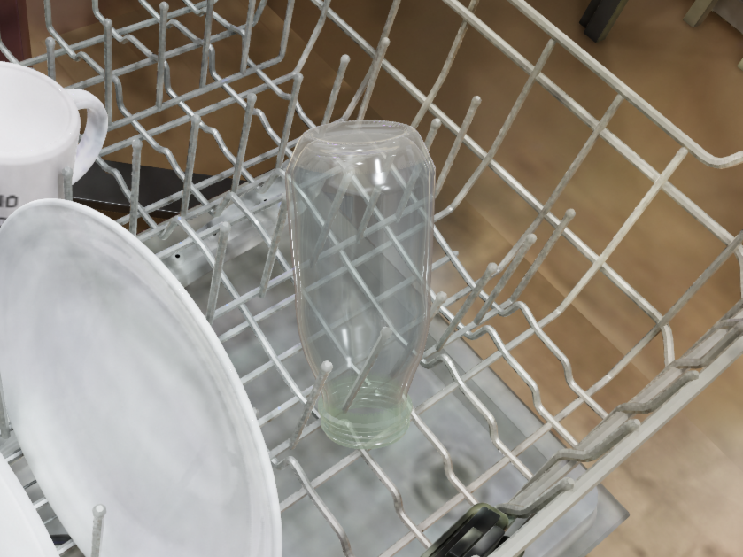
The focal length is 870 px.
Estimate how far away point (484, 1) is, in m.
1.781
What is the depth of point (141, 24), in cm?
68.1
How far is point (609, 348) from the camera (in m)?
1.338
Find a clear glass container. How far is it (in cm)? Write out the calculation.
Pixel: (376, 277)
Edge pixels: (360, 120), (360, 448)
Size in the image = 448 - 120 = 328 px
True size: about 17.3 cm
Depth = focal length * true size / size in the image = 870 * 17.3 / 328 = 45.9 cm
